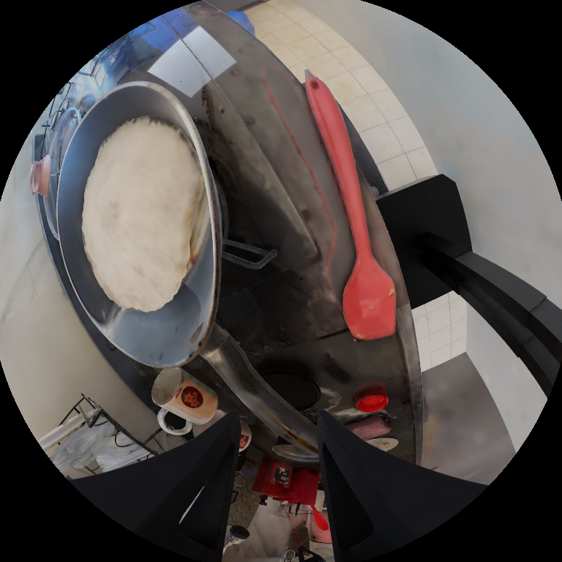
Of the frying pan at (177, 342) and the printed mug at (203, 405), is the latter farther from the camera?
A: Yes B: No
A
In the actual world, the printed mug at (203, 405) is how far from the wire dish rack at (107, 417)?
A: 16.6 cm B: 48.0 cm C: 28.2 cm
A
How far is the frying pan at (177, 342) to the cooked food at (137, 189)?
A: 27.6 cm B: 13.3 cm
B
How far is the red spatula at (360, 291) located from the spot at pixel (153, 195)?
A: 11.5 cm B: 19.5 cm
B
